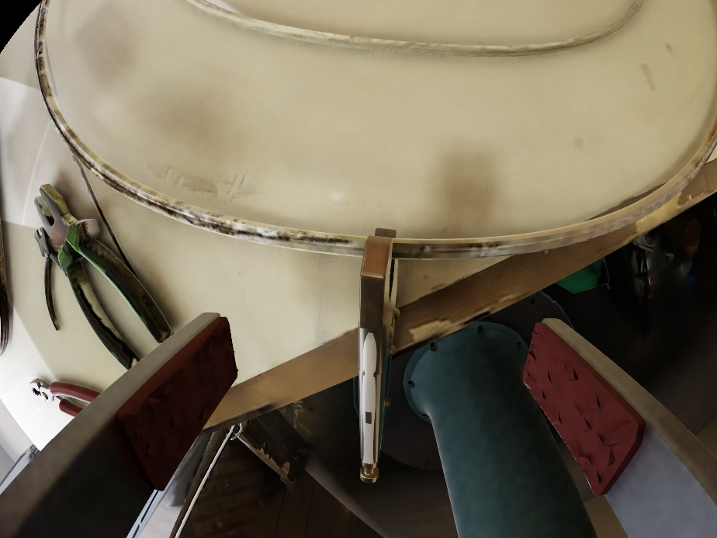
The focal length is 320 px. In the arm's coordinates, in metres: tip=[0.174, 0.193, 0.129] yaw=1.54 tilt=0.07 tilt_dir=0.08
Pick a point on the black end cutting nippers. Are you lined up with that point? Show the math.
Black end cutting nippers: pixel (40, 236)
Going straight down, the gripper lands at: (380, 283)
Error right in the picture ~ -0.257 m
Error up in the picture ~ 0.028 m
Picture right, in the arm's axes = (cos(yaw), sin(yaw)) = (cos(1.54), sin(1.54)) = (0.031, 1.000)
Picture up, in the arm's axes = (-sin(yaw), cos(yaw)) = (-1.000, 0.031)
Move = error right * picture right + error up * picture up = -0.257 * (0.031, 1.000) + 0.028 * (-1.000, 0.031) = (-0.036, -0.256) m
Goal = tip + move = (0.174, 0.193) + (-0.036, -0.256) = (0.138, -0.063) m
Length of the move = sqrt((-0.036)**2 + (-0.256)**2) = 0.259 m
Lined up (within 0.02 m)? 0.259 >= 0.02, so no
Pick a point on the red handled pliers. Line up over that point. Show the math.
Red handled pliers: pixel (57, 387)
Going straight down, the gripper lands at: (380, 283)
Error right in the picture ~ -0.319 m
Error up in the picture ~ -0.116 m
Picture right, in the arm's axes = (cos(yaw), sin(yaw)) = (cos(1.54), sin(1.54)) = (0.031, 1.000)
Picture up, in the arm's axes = (-sin(yaw), cos(yaw)) = (-1.000, 0.031)
Move = error right * picture right + error up * picture up = -0.319 * (0.031, 1.000) + (-0.116) * (-1.000, 0.031) = (0.106, -0.323) m
Goal = tip + move = (0.174, 0.193) + (0.106, -0.323) = (0.280, -0.130) m
Length of the move = sqrt(0.106**2 + (-0.323)**2) = 0.340 m
Lined up already (within 0.02 m)? 0.340 >= 0.02, so no
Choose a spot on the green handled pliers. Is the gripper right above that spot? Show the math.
Green handled pliers: pixel (71, 230)
Going straight down, the gripper lands at: (380, 283)
Error right in the picture ~ -0.199 m
Error up in the picture ~ 0.027 m
Picture right, in the arm's axes = (cos(yaw), sin(yaw)) = (cos(1.54), sin(1.54)) = (0.031, 1.000)
Picture up, in the arm's axes = (-sin(yaw), cos(yaw)) = (-1.000, 0.031)
Move = error right * picture right + error up * picture up = -0.199 * (0.031, 1.000) + 0.027 * (-1.000, 0.031) = (-0.033, -0.198) m
Goal = tip + move = (0.174, 0.193) + (-0.033, -0.198) = (0.141, -0.005) m
Length of the move = sqrt((-0.033)**2 + (-0.198)**2) = 0.201 m
Lined up (within 0.02 m)? 0.201 >= 0.02, so no
